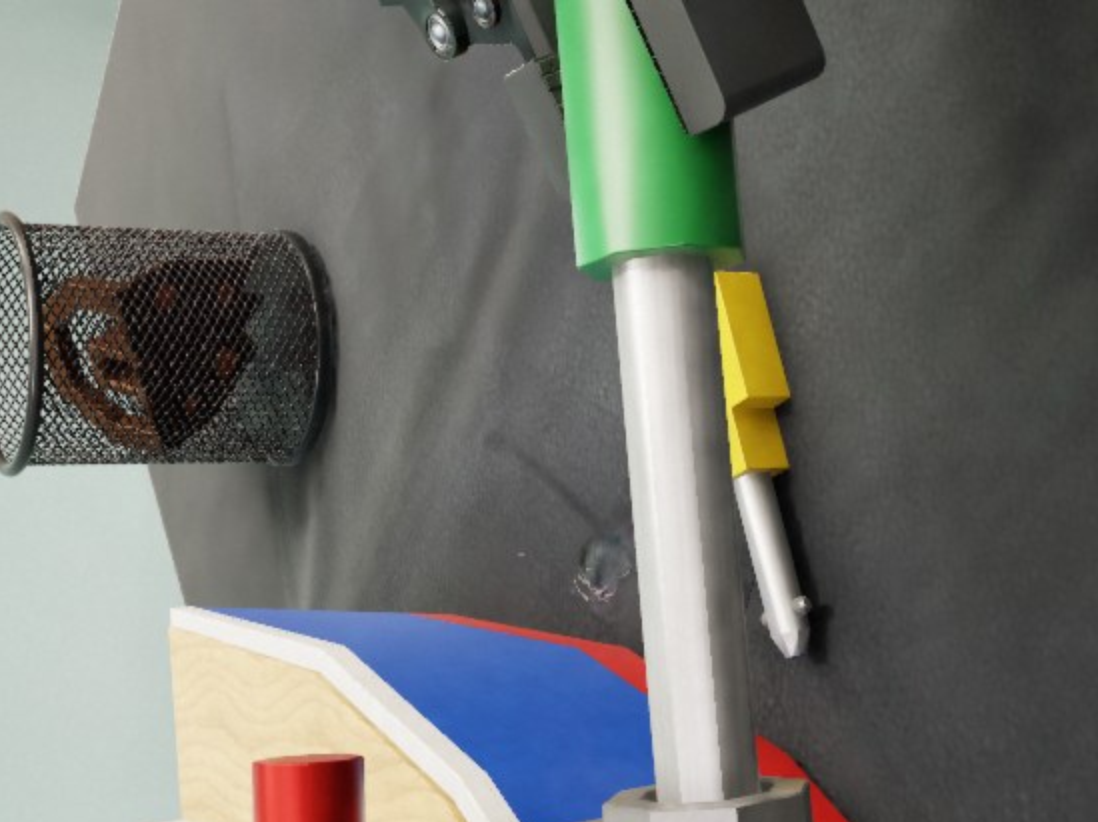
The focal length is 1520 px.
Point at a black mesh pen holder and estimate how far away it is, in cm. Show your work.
Location: (293, 391)
Opposite edges: (153, 228), (153, 463)
Size in pixels = 463 − 228 = 235 px
Physical size ≈ 7.8 cm
Depth = focal length × physical size / size in pixels = 1520 × 7.8 / 235 = 50.5 cm
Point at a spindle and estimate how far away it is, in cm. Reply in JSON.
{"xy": [671, 205], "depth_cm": 17.7}
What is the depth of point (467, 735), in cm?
29.5
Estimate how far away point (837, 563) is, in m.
0.312
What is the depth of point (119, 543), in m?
0.979
